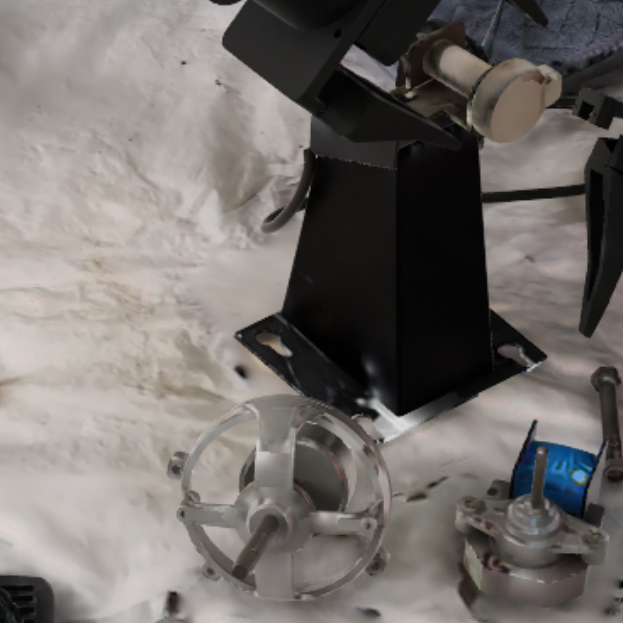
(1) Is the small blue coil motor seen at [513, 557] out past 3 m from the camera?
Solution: No
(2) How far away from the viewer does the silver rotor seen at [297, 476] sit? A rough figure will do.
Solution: 1.5 m
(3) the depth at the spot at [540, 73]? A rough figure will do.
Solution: 1.5 m
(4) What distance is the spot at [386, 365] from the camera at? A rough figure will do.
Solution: 1.6 m
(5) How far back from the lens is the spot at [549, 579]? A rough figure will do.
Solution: 1.5 m
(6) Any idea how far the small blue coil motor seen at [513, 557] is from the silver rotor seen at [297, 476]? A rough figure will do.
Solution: 0.1 m
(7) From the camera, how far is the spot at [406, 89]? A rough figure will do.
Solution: 1.5 m
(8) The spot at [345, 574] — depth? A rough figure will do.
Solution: 1.5 m
